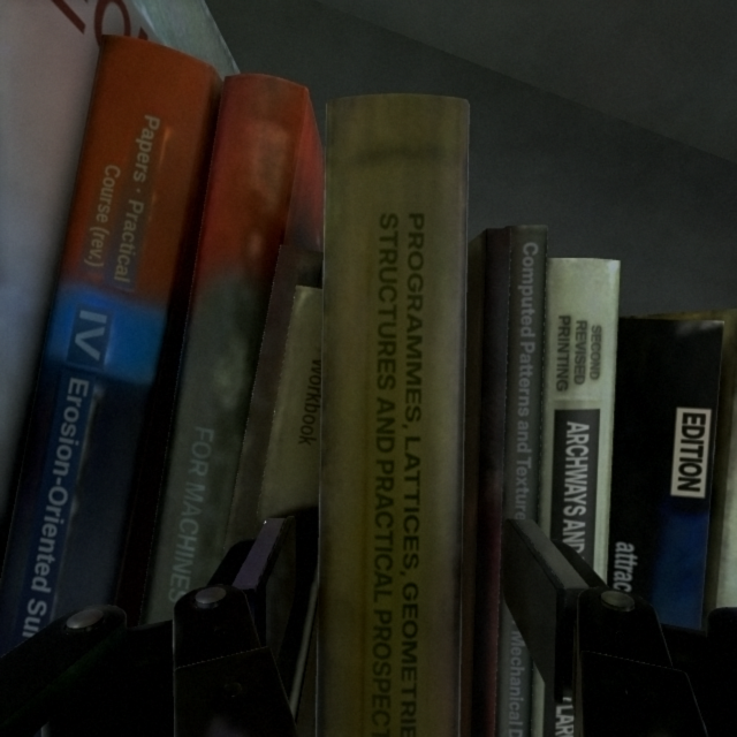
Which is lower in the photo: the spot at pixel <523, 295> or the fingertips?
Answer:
the fingertips
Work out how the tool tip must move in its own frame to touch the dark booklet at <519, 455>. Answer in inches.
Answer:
1.5 to the right, 0.8 up, 0.8 forward
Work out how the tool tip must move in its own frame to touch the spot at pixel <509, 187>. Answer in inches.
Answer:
3.3 to the right, 5.9 up, 7.9 forward
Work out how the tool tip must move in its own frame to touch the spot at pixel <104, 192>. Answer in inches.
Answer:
3.5 to the left, 4.0 up, 1.2 forward
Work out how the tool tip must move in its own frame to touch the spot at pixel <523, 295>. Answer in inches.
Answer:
1.5 to the right, 2.7 up, 0.8 forward
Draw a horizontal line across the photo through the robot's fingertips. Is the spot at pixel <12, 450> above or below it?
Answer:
above
